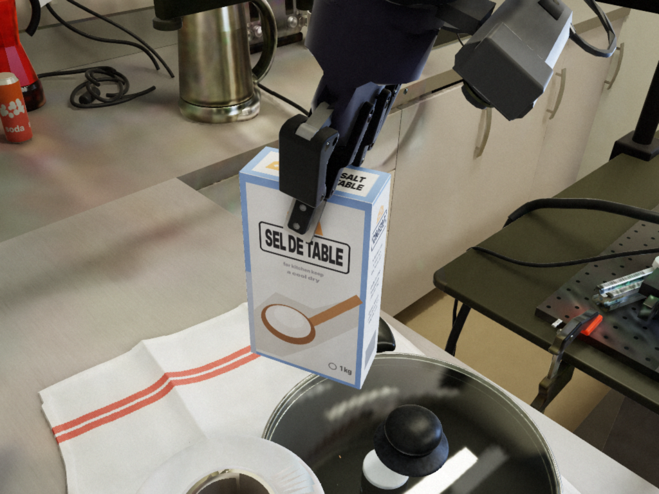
the kettle at pixel (215, 89)–the drink can at pixel (21, 125) distance:
14 in
the kettle at pixel (215, 89) z-depth:
49 in
distance between the surface at (520, 116) and the surface at (163, 446):
20 in
closest to lens, the surface at (443, 186) or the drink can at pixel (21, 125):
The drink can at pixel (21, 125)
